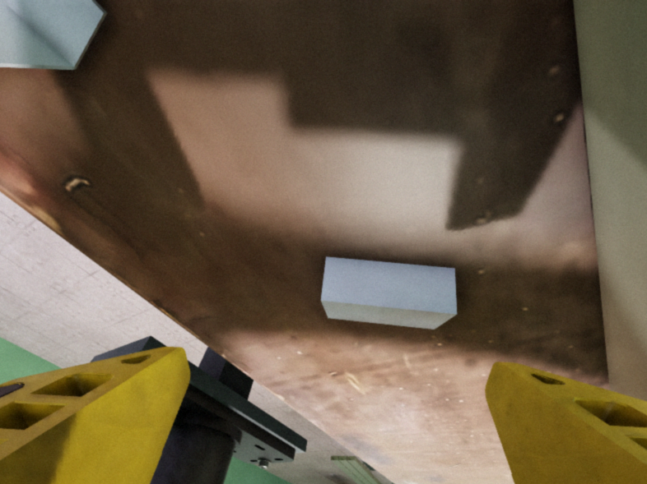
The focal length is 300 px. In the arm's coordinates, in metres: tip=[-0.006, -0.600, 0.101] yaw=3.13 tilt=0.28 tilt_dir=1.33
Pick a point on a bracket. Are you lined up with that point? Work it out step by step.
Bracket: at (349, 288)
Going straight down, the gripper lands at: (345, 256)
Gap right in the image ≈ 0.002 m
Gap up in the image ≈ -0.006 m
Image right, in the arm's axes = (cos(yaw), sin(yaw)) = (cos(3.13), sin(3.13)) = (-1.000, 0.012)
Image up, in the arm's axes = (-sin(yaw), cos(yaw)) = (-0.012, -1.000)
Move = gap right · image right + gap up · image up = 0.002 · (-1.000, 0.012) + (-0.006) · (-0.012, -1.000) = (-0.002, 0.006) m
New position = tip + move = (-0.006, -0.600) + (-0.002, 0.006) = (-0.008, -0.594) m
Distance to move = √((-0.002)² + 0.006²) = 0.006 m
Lined up (within 0.02 m)? 0.006 < 0.02, so yes
